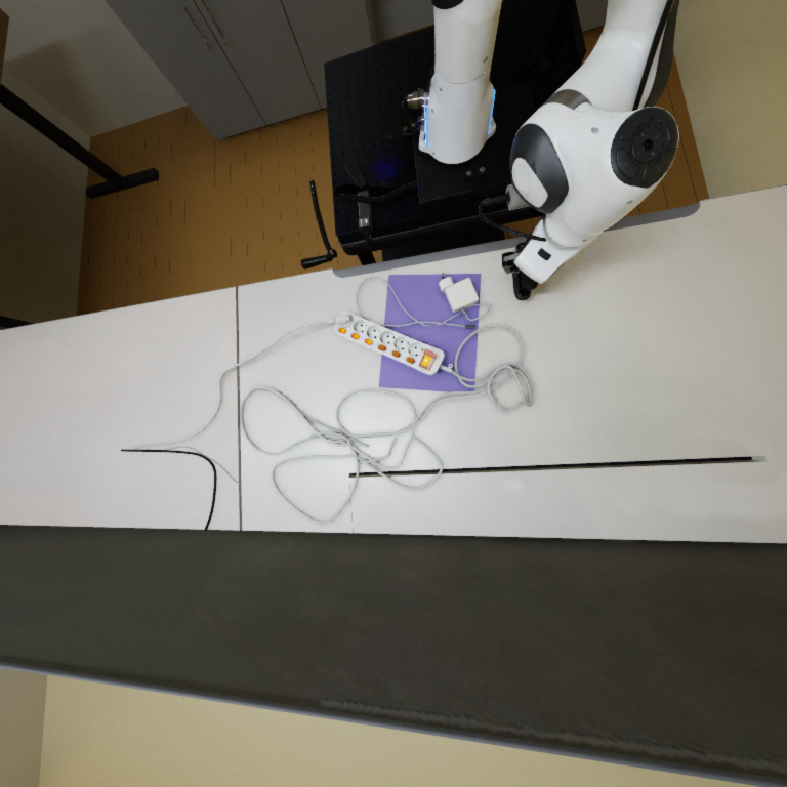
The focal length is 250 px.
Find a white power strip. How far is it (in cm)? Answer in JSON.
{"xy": [423, 356], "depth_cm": 64.3}
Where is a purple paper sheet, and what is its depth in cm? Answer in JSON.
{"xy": [427, 291], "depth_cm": 70.0}
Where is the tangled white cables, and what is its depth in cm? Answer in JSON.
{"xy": [497, 368], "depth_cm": 61.5}
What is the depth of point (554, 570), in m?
0.465
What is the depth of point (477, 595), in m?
0.409
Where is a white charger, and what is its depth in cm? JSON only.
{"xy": [458, 295], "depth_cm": 65.4}
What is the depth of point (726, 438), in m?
0.549
